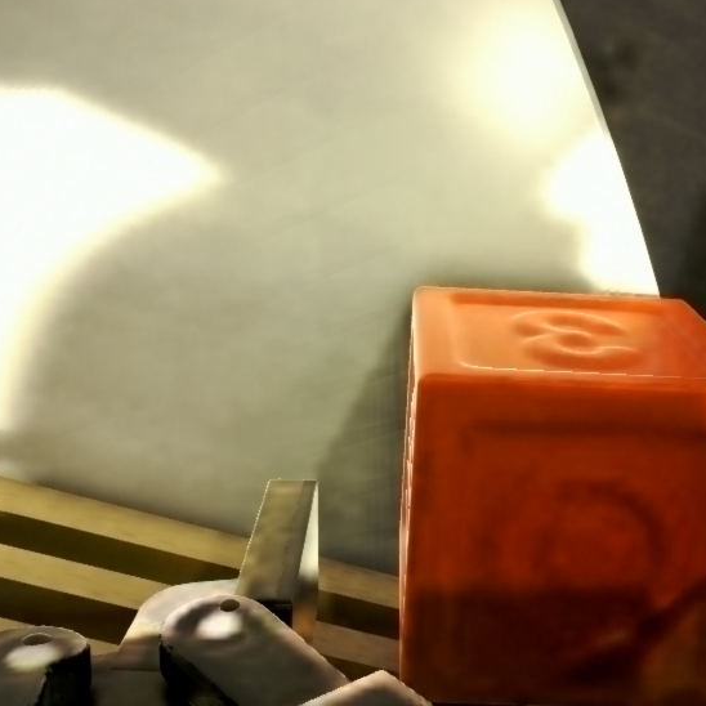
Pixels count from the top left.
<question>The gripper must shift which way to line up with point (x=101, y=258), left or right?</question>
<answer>left</answer>
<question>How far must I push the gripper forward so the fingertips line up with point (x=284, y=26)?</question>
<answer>0.033 m</answer>
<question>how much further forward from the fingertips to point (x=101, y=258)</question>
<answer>0.034 m</answer>
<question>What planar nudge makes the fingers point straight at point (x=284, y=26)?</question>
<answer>0.050 m to the left; 0.078 m up</answer>
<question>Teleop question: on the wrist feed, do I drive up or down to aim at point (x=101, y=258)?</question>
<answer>up</answer>
